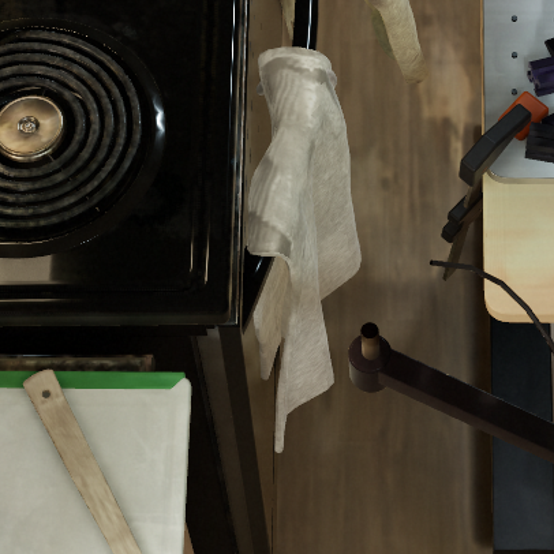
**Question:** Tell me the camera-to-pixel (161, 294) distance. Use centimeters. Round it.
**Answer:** 158

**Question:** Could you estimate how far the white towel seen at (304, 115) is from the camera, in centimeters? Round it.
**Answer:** 172

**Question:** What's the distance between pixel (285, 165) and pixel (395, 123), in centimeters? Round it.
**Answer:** 102

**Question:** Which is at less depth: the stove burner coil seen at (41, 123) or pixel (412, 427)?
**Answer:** stove burner coil seen at (41, 123)

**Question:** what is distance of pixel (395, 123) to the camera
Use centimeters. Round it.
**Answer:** 269

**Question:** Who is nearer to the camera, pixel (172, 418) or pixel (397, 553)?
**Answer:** pixel (172, 418)

